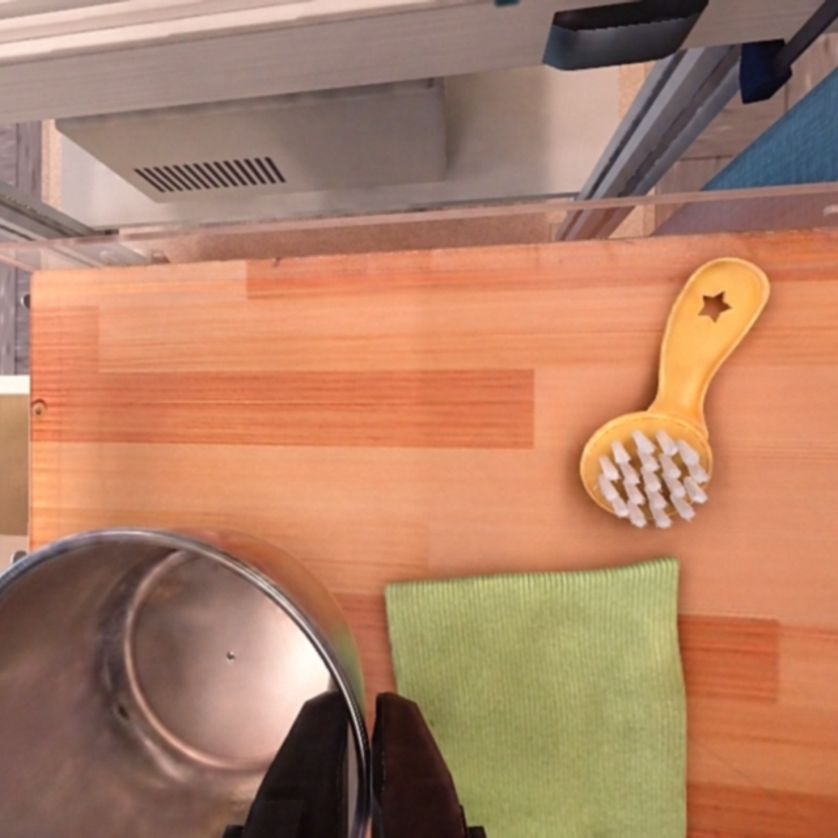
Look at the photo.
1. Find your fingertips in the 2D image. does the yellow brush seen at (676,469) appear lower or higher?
Higher.
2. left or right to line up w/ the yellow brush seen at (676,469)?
Right.
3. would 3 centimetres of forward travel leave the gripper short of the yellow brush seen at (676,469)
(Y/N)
N.
